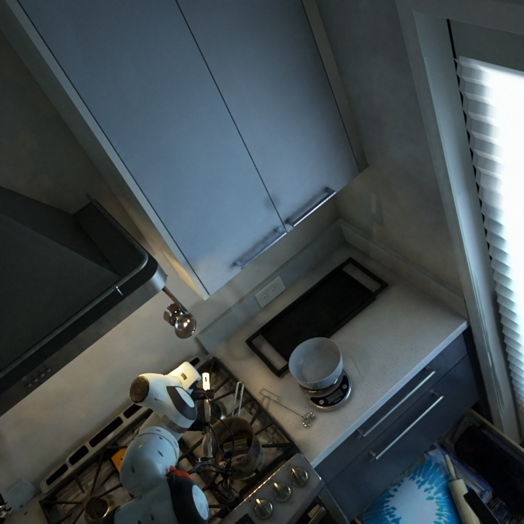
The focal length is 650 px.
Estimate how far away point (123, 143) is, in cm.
154.0
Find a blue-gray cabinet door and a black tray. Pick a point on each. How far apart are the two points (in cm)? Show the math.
Blue-gray cabinet door: pixel (212, 219), depth: about 178.5 cm
Black tray: pixel (327, 313), depth: about 234.2 cm
Difference across the image: about 48.3 cm
Depth difference = 234.2 - 178.5 = 55.7 cm
Total distance = sqrt(difference across the image^2 + depth difference^2) = sqrt(48.3^2 + 55.7^2) = 73.7 cm
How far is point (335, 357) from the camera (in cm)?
216.0
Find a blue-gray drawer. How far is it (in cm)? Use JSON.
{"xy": [437, 414], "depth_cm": 234.7}
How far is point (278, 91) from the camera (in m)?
1.726
